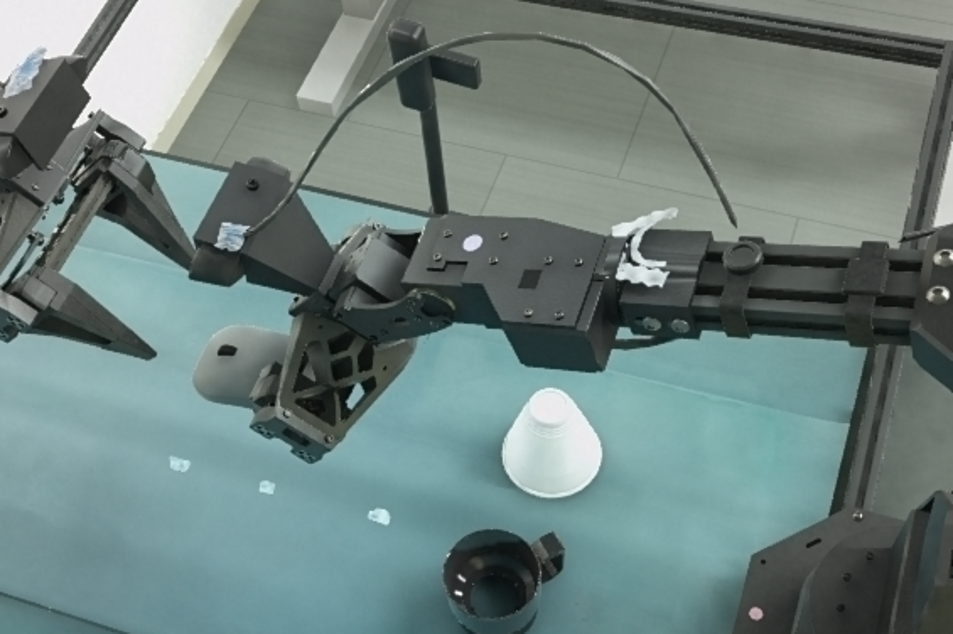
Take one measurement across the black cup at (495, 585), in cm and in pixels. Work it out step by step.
Real size ≈ 7.6 cm
Endpoints: (443, 583), (541, 588)
Size in pixels = √((541 − 443)² + (588 − 583)²) = 98 px
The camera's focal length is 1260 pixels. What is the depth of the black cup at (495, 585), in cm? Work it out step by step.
Depth = focal length × real size ÷ size in pixels = 1260 × 7.6 ÷ 98 = 97.7 cm
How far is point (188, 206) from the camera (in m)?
1.228
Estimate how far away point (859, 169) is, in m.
2.085
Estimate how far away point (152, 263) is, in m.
1.194
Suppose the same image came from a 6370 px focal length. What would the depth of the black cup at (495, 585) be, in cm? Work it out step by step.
Depth = focal length × real size ÷ size in pixels = 6370 × 7.6 ÷ 98 = 494.0 cm
